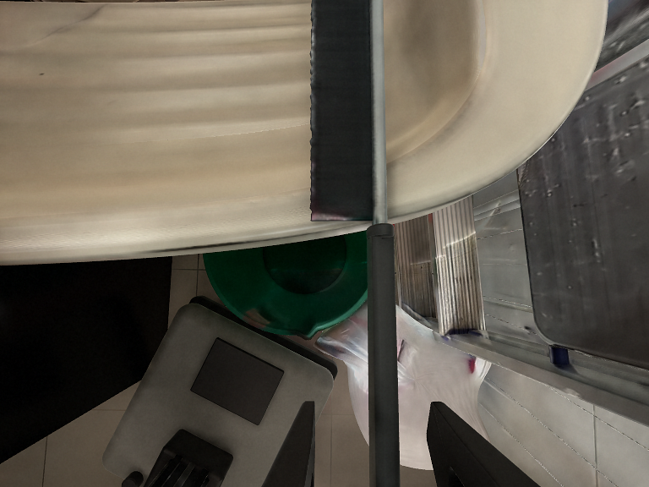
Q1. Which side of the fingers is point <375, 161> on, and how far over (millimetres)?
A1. 3 mm to the right.

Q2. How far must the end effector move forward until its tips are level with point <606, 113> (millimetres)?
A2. 234 mm.

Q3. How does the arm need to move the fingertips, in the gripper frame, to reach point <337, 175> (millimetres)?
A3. 9 mm to the left; 64 mm up; 32 mm forward.

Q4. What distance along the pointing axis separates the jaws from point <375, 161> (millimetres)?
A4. 33 mm.

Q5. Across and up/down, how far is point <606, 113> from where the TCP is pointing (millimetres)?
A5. 245 mm to the right; 99 mm up.

